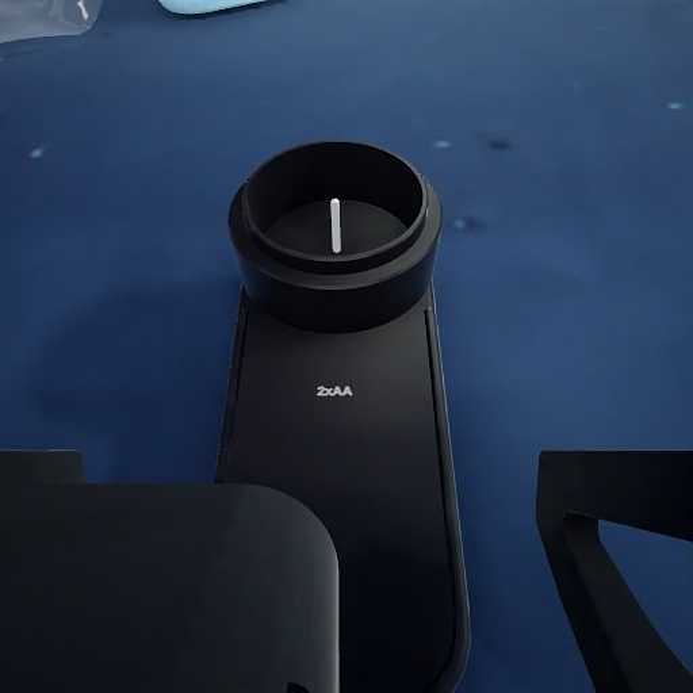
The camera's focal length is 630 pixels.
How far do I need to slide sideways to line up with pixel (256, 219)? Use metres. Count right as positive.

-0.018

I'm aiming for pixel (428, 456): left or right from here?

right

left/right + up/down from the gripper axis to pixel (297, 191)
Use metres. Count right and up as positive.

[-0.008, 0.056]

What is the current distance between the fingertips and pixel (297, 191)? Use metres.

0.099

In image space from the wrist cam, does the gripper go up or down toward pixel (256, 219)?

up

